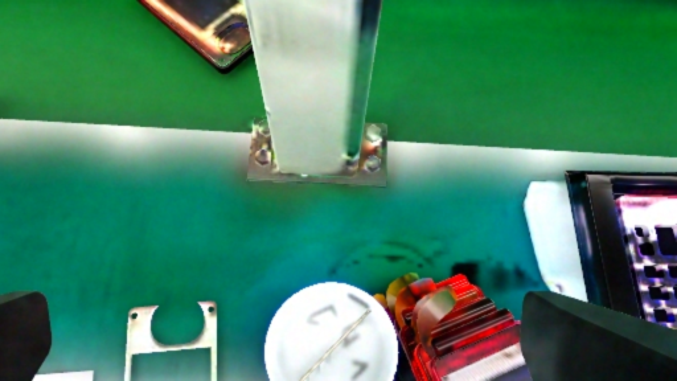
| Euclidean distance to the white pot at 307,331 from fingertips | 17.4 cm |
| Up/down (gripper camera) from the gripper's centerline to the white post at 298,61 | up |
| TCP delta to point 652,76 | right: 23.8 cm, up: 4.7 cm, forward: 29.6 cm |
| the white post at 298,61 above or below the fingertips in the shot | above |
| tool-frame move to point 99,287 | left: 13.1 cm, down: 7.6 cm, forward: 19.6 cm |
